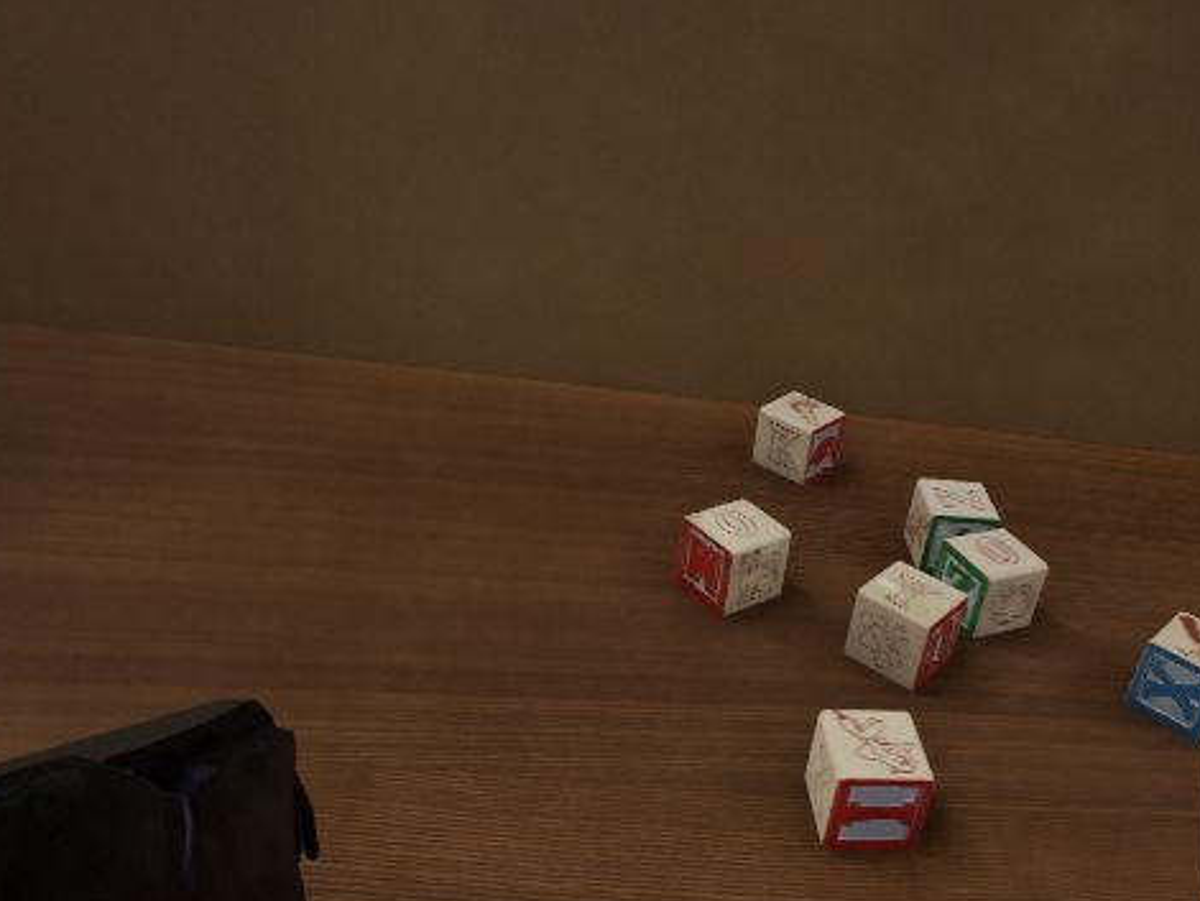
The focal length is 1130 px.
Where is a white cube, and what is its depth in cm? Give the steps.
Position in the image: (744, 570)
Edge pixels: (725, 614), (740, 500)
Apparent size = √((740 − 725)² + (614 − 500)²) = 115 px
True size ≈ 4.6 cm
Depth = focal length × true size ÷ apparent size = 1130 × 4.6 ÷ 115 = 45.2 cm
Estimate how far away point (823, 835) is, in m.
0.33
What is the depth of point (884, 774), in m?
0.32
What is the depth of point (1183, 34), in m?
0.50
